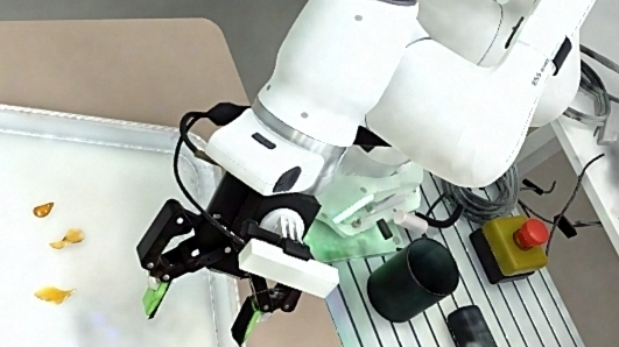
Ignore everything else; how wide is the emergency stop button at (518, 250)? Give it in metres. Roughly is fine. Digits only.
0.1
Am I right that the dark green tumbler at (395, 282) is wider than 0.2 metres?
no
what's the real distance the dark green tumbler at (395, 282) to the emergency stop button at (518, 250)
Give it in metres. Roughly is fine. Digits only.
0.2
